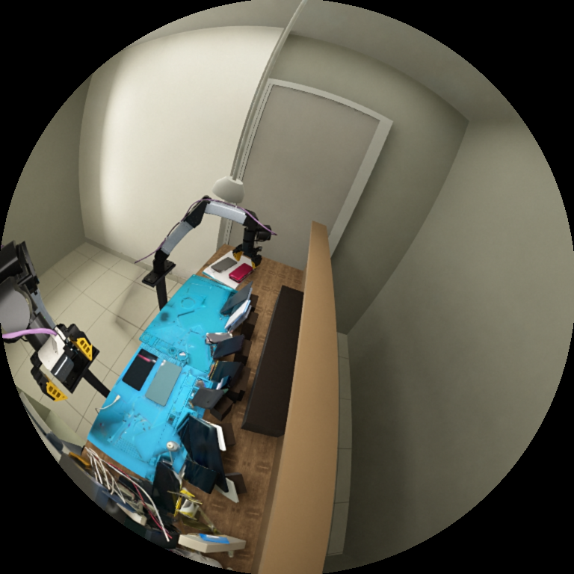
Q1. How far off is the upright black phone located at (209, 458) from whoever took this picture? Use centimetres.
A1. 34

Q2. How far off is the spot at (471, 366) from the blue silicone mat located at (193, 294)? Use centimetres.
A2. 140

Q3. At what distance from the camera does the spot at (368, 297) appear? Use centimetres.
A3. 190

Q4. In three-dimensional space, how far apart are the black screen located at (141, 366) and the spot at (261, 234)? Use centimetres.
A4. 75

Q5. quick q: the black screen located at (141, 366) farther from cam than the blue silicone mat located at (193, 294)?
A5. No

